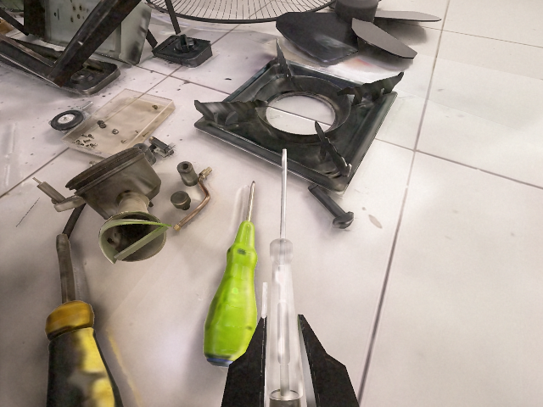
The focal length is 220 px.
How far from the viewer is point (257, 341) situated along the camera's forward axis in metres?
0.09

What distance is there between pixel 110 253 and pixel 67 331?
0.09 m

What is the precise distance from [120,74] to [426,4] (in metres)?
0.74

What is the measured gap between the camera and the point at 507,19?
20.22 inches

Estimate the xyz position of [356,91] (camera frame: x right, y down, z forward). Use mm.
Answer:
(122, -161, 317)

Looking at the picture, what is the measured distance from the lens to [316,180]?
24.9 cm

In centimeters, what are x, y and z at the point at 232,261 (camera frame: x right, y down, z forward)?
(-3.4, 5.0, 19.0)

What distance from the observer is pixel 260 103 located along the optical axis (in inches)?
11.75

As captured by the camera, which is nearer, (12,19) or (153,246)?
(153,246)

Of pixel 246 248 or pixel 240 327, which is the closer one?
pixel 240 327

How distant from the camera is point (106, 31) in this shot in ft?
1.17

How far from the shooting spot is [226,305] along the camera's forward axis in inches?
6.42

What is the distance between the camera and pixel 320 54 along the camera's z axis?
0.40 metres

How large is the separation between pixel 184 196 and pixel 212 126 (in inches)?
4.61

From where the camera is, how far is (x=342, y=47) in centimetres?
41.6

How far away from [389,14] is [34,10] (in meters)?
0.73

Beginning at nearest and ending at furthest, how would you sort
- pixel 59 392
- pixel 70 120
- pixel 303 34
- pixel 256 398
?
pixel 256 398, pixel 59 392, pixel 70 120, pixel 303 34
